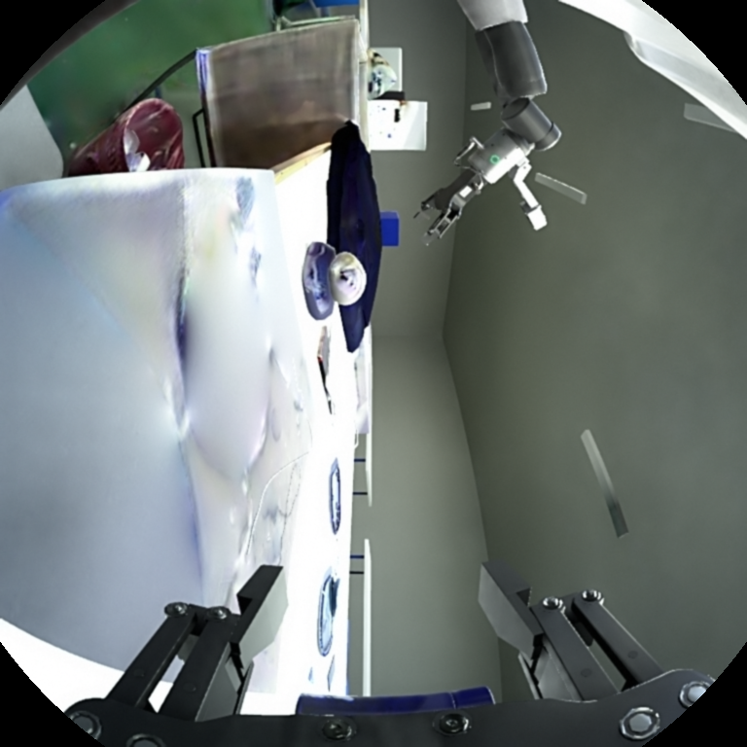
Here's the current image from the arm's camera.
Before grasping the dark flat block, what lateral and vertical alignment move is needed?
Left by 3.2 inches, up by 4.2 inches
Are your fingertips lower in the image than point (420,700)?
No
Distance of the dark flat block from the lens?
About 19.3 inches
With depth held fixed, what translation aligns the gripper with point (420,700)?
Right by 1.9 inches, down by 10.8 inches
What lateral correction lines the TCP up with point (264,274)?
Left by 3.5 inches
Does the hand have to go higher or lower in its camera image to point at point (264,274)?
Up
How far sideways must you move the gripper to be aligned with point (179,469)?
Left by 3.5 inches
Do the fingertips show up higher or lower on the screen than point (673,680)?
Higher
